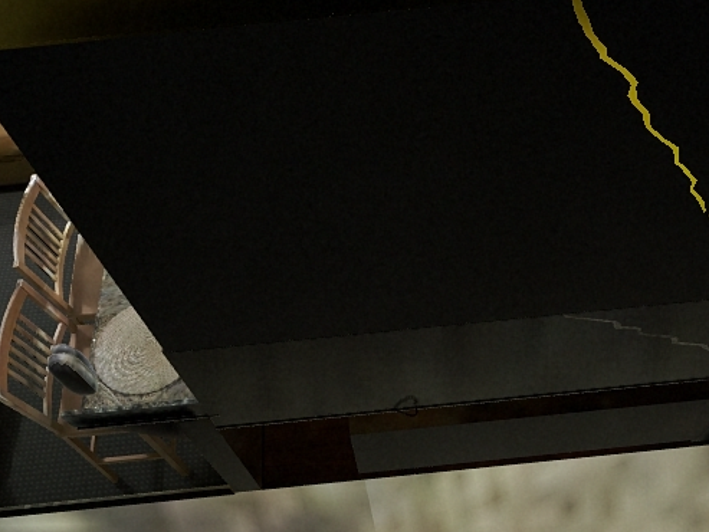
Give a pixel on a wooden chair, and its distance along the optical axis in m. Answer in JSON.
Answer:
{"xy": [79, 344], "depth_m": 2.732}

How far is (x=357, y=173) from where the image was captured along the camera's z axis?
1253 millimetres

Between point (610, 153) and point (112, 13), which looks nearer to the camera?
point (112, 13)

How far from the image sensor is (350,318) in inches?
67.96

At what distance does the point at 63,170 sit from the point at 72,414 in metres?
1.217

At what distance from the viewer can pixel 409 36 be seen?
1.002 meters

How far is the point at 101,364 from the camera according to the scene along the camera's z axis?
234.0 cm

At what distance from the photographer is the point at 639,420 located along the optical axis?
260.6 cm

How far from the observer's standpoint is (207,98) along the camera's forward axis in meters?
1.076

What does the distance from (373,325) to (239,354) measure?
0.399 meters

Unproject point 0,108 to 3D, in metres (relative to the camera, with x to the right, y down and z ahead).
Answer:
(-0.574, -0.255, 1.065)

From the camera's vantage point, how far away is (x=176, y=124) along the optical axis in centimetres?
111.8

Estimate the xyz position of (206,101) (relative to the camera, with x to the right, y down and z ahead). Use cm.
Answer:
(-24.5, -27.3, 108.1)

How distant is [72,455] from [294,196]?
2.495m

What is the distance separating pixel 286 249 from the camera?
1445 millimetres

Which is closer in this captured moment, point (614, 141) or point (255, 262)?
point (614, 141)

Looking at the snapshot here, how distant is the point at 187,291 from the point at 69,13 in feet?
2.323

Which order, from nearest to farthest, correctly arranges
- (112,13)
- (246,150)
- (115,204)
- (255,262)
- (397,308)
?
(112,13) → (246,150) → (115,204) → (255,262) → (397,308)
